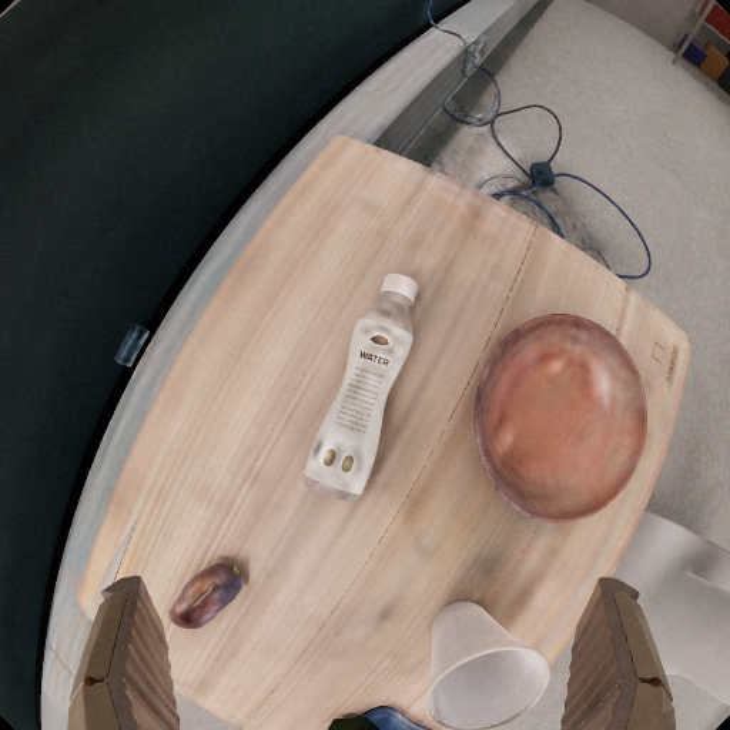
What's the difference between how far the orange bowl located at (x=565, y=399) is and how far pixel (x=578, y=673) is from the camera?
about 275 millimeters
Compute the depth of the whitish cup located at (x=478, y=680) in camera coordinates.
about 229 millimeters
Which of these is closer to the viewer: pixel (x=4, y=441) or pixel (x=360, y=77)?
pixel (x=4, y=441)
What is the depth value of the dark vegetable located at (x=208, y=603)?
about 277 millimeters
